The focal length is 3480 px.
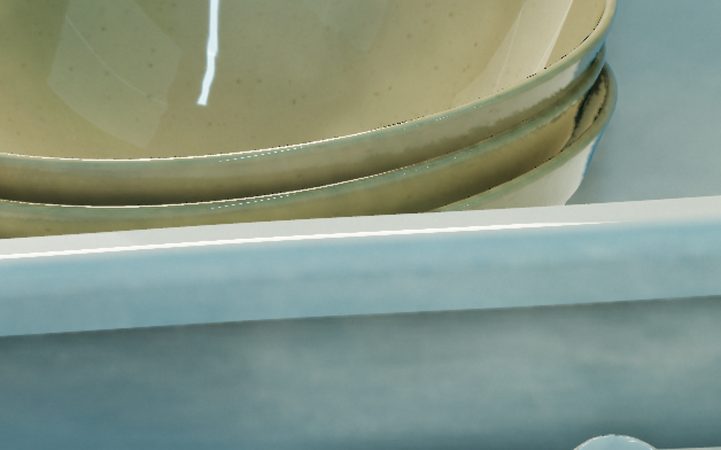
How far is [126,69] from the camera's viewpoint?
1.085 metres

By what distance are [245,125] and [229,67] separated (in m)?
0.021

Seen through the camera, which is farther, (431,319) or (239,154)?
(239,154)

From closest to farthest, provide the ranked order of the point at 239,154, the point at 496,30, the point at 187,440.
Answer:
the point at 187,440, the point at 239,154, the point at 496,30

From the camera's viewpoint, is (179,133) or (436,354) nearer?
(436,354)

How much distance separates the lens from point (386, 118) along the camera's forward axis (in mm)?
1070

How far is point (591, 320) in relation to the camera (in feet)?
2.502

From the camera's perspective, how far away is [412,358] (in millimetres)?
770

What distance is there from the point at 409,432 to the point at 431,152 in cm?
15.4

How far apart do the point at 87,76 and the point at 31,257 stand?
33.7cm

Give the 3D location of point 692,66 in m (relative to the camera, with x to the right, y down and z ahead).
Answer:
(0.106, -0.051, 1.106)

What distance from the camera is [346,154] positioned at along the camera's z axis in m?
0.903

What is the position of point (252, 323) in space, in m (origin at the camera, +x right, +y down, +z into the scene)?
(-0.024, 0.022, 0.769)

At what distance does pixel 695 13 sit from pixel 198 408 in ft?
1.208

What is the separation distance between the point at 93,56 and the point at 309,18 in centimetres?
6.9

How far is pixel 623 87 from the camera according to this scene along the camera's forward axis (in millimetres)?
1111

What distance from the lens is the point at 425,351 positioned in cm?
76.9

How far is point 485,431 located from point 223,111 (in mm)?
326

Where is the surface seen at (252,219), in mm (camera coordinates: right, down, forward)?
(-28, -1, 905)

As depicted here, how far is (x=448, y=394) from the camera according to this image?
774 millimetres

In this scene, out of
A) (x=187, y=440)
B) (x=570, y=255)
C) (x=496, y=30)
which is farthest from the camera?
(x=496, y=30)

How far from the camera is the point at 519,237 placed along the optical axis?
2.408 feet

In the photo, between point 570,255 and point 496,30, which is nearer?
point 570,255
